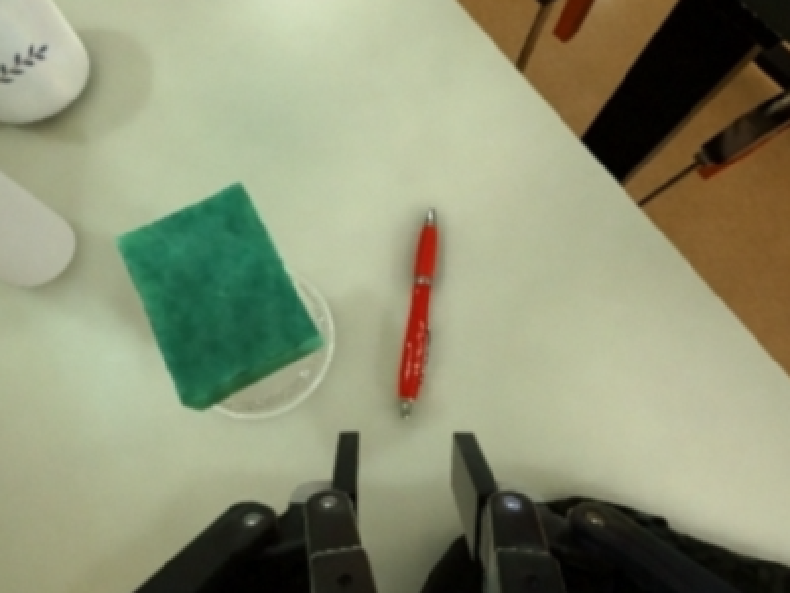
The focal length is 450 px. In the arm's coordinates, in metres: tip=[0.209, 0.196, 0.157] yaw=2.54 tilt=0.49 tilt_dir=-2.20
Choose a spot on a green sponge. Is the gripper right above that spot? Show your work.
Green sponge: at (263, 324)
Where the gripper would land: (389, 449)
Offset right in the picture ≈ -0.055 m
Offset up in the picture ≈ 0.051 m
Picture right, in the arm's axes = (cos(yaw), sin(yaw)) = (cos(2.54), sin(2.54)) = (-0.824, 0.566)
Picture up, in the arm's axes = (-sin(yaw), cos(yaw)) = (-0.566, -0.824)
Move = offset right × picture right + offset up × picture up = -0.055 × (-0.824, 0.566) + 0.051 × (-0.566, -0.824) = (0.016, -0.073) m
Target = tip + move = (0.209, 0.196) + (0.016, -0.073) = (0.225, 0.123) m
Distance to move = √(0.016² + (-0.073)²) = 0.075 m
Lined up (within 0.02 m)? 0.075 ≥ 0.02, so no
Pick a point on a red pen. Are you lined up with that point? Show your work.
Red pen: at (408, 353)
Where the gripper would land: (389, 449)
Offset right in the picture ≈ 0.012 m
Offset up in the picture ≈ 0.055 m
Picture right, in the arm's axes = (cos(yaw), sin(yaw)) = (cos(2.54), sin(2.54)) = (-0.824, 0.566)
Picture up, in the arm's axes = (-sin(yaw), cos(yaw)) = (-0.566, -0.824)
Move = offset right × picture right + offset up × picture up = 0.012 × (-0.824, 0.566) + 0.055 × (-0.566, -0.824) = (-0.041, -0.039) m
Target = tip + move = (0.209, 0.196) + (-0.041, -0.039) = (0.168, 0.157) m
Distance to move = √((-0.041)² + (-0.039)²) = 0.057 m
Lined up (within 0.02 m)? 0.057 ≥ 0.02, so no
